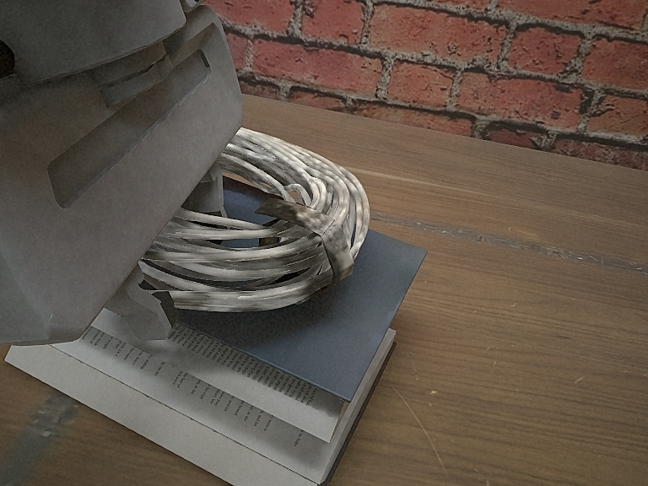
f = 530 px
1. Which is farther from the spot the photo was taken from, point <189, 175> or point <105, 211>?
Point <189, 175>.
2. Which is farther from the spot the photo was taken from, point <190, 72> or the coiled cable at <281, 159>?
The coiled cable at <281, 159>.
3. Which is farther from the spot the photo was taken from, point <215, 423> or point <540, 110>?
Point <540, 110>.
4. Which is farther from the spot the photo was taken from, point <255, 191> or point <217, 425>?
Point <255, 191>.
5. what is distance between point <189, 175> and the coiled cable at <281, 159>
119 mm.
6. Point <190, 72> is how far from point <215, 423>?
206 mm.
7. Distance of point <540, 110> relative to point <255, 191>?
521 mm.
